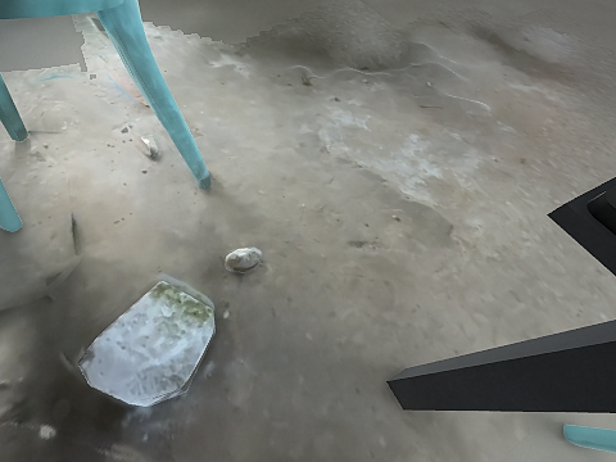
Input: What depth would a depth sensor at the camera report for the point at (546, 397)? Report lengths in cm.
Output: Close to 26.7 cm.
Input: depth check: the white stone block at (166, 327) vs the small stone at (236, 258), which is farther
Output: The small stone is the more distant one.
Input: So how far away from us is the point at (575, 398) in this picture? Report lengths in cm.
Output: 24.8 cm from the camera.
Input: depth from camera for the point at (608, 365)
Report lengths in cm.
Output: Roughly 22.2 cm.
